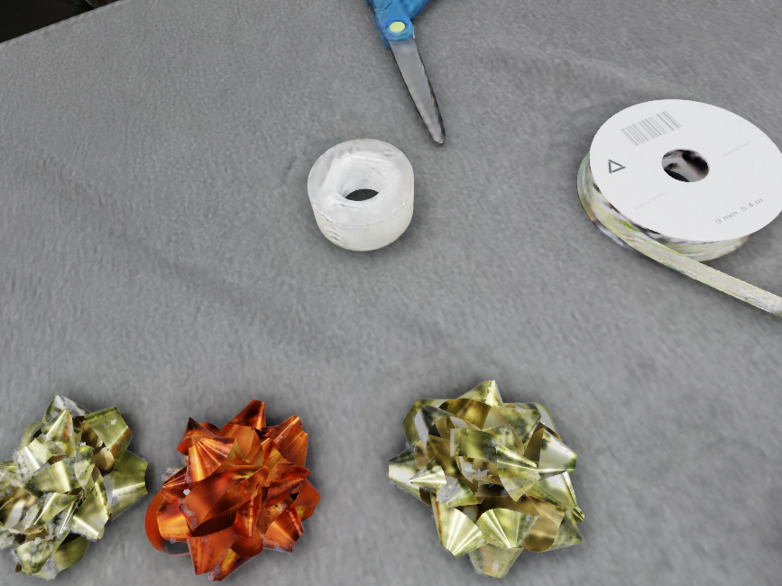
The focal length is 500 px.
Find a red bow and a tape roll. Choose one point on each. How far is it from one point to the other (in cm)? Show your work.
Red bow: at (207, 493), depth ~ 18.9 cm
Tape roll: at (359, 220), depth ~ 24.0 cm
Gap across the image ~ 12.3 cm
Depth gap = 24.0 - 18.9 = 5.1 cm
Distance = sqrt(gap across the image**2 + depth gap**2) = sqrt(12.3**2 + 5.1**2) = 13.3 cm
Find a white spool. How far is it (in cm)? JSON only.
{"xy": [731, 162], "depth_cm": 23.2}
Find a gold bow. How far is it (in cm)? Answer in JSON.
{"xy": [54, 499], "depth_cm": 19.9}
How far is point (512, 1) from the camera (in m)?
0.333
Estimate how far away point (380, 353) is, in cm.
23.6
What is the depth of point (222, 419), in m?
0.232
